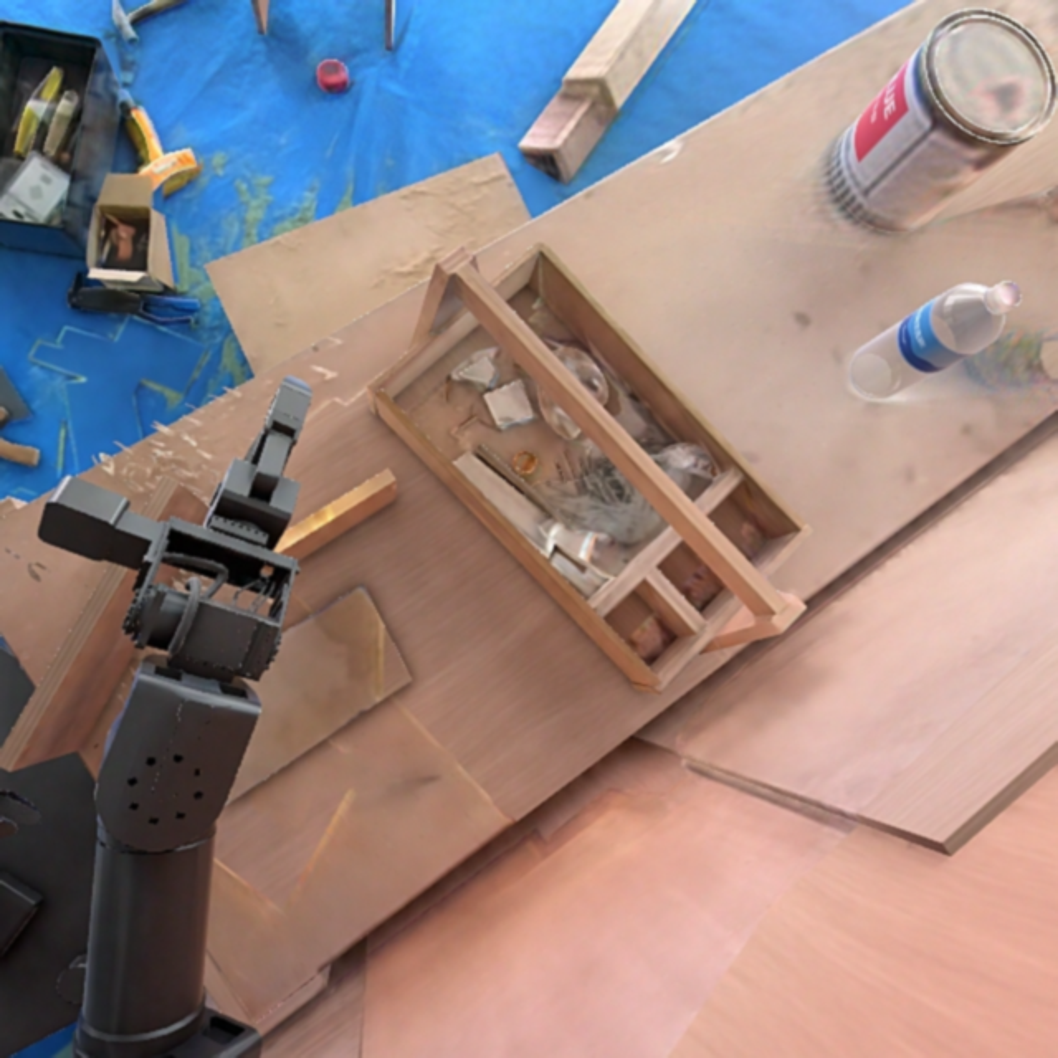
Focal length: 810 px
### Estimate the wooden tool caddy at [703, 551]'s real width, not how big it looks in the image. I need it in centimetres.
27.5 centimetres

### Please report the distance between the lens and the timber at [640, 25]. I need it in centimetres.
182.4 centimetres

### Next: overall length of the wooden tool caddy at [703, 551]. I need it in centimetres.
50.3 centimetres

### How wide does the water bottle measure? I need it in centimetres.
7.6 centimetres

